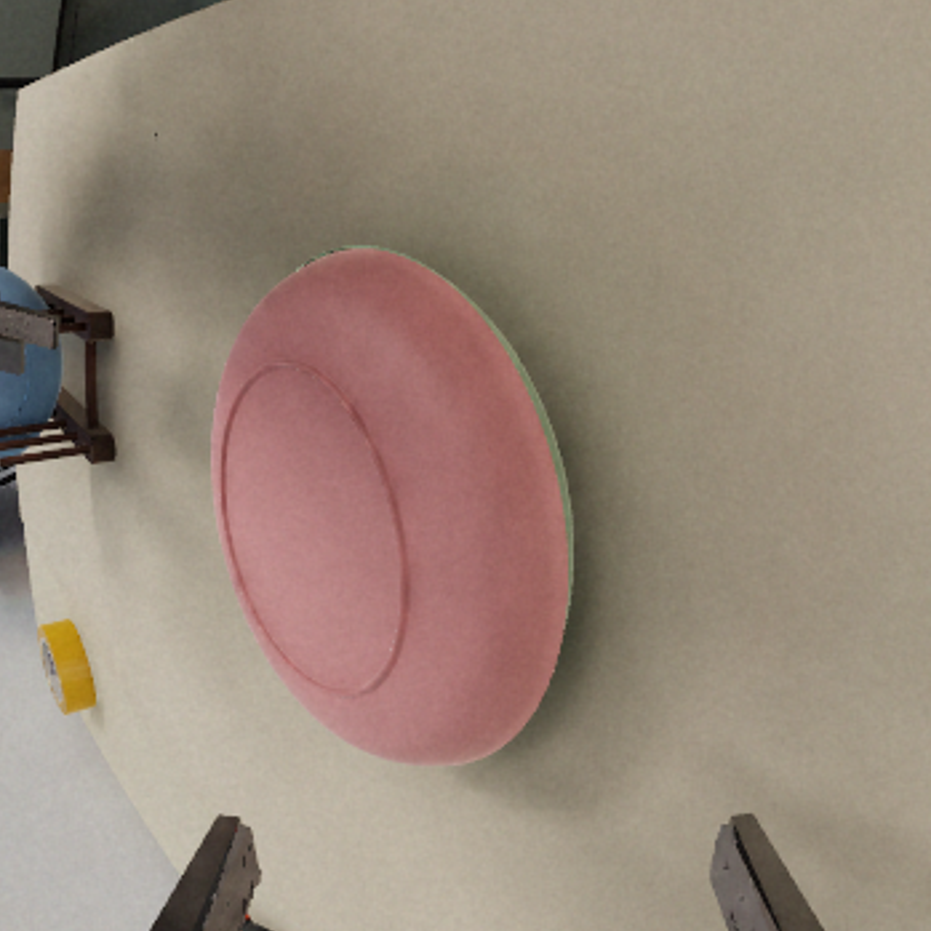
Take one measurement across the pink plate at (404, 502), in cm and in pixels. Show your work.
True size: about 17.2 cm
Opposite edges: (325, 256), (452, 765)
Size in the image = sqrt((452 - 325)^2 + (765 - 256)^2) = 525 px
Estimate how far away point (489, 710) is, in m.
0.213
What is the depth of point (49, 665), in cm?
80.4
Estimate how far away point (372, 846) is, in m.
0.360
